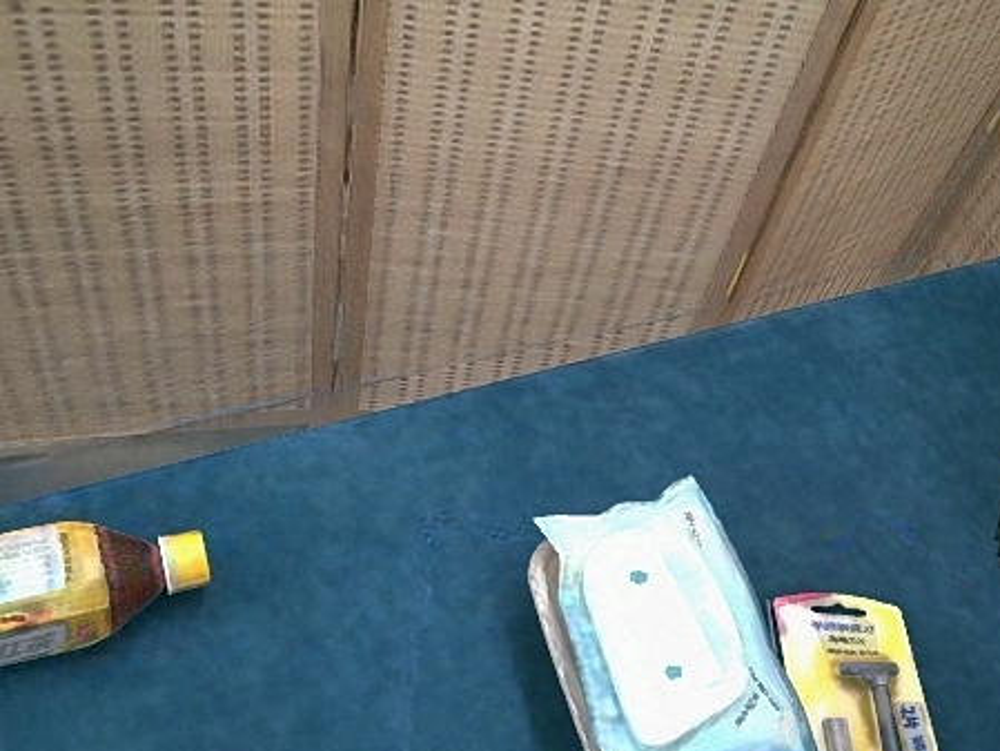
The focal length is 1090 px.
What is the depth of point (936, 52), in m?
1.262
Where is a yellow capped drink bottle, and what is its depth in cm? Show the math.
Location: (54, 613)
Edges: (63, 521), (88, 646)
Size in the image = √((88 − 63)² + (646 − 521)²) = 127 px
True size ≈ 7.0 cm
Depth = focal length × true size / size in the image = 1090 × 7.0 / 127 = 60.1 cm
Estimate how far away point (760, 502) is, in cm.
77.4
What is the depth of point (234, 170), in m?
1.191
